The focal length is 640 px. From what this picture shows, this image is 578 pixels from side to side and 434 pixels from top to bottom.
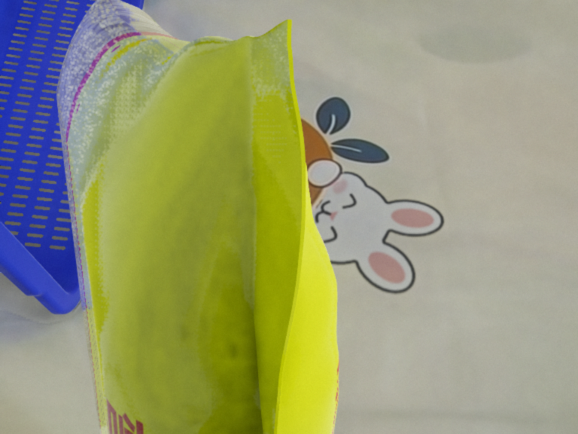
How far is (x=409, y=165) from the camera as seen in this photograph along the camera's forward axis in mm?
459

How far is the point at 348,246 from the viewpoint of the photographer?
41.9 centimetres

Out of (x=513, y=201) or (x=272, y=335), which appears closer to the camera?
(x=272, y=335)

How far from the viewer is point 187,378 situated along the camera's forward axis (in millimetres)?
91

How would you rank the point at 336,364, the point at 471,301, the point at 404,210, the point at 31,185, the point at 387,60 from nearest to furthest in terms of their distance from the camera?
the point at 336,364
the point at 471,301
the point at 404,210
the point at 31,185
the point at 387,60

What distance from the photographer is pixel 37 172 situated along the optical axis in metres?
0.482

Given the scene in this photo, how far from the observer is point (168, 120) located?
0.080 meters

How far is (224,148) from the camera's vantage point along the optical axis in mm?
75

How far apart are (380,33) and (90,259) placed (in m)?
0.478

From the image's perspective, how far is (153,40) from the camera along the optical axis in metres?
0.107

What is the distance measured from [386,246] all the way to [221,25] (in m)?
0.274

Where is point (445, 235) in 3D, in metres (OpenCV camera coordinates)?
(0.101, 0.012, 0.413)

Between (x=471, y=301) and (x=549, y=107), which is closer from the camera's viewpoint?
(x=471, y=301)

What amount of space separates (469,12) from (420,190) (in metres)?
0.188

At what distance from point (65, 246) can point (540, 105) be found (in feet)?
1.211

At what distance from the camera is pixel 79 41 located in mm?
164

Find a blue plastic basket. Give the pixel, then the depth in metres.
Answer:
(49, 283), 0.399 metres

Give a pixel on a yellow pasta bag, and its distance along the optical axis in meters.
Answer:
[208,157], 0.077 meters

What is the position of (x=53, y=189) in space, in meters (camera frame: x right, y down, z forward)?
(-0.176, -0.021, 0.479)
